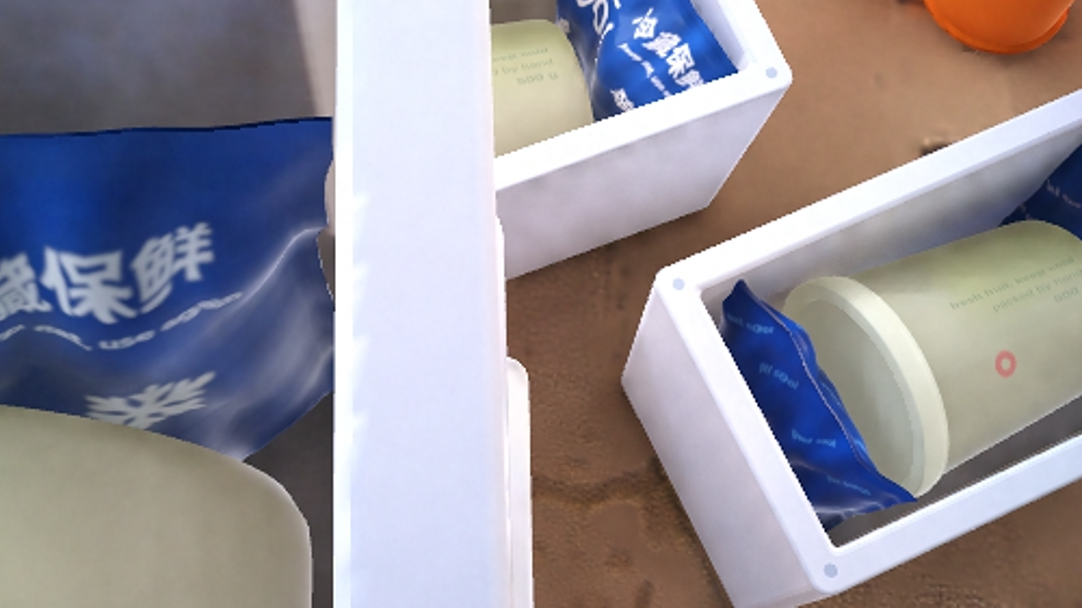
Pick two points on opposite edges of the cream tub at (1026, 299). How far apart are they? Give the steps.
True span ≈ 8.5 cm
Edge pixels: (960, 240), (1047, 415)
Span in pixels = √((1047 - 960)² + (415 - 240)²) = 195 px
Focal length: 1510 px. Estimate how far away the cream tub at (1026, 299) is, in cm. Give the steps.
Depth = focal length · true span / span in pixels = 1510 · 8.5 / 195 = 65.8 cm
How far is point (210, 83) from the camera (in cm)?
22.5
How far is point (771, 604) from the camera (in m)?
0.66
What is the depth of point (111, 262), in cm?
17.1
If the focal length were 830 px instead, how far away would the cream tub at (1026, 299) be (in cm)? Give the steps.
Depth = focal length · true span / span in pixels = 830 · 8.5 / 195 = 36.2 cm
